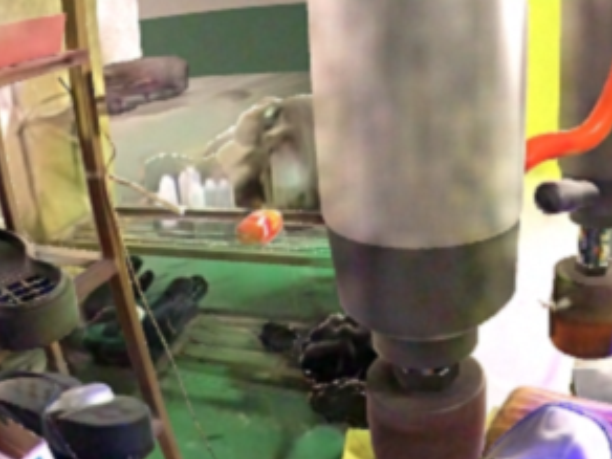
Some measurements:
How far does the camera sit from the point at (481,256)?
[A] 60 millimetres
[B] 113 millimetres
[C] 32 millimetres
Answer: B
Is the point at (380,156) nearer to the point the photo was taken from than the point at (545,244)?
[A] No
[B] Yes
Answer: B
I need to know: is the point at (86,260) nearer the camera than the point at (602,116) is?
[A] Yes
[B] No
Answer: B
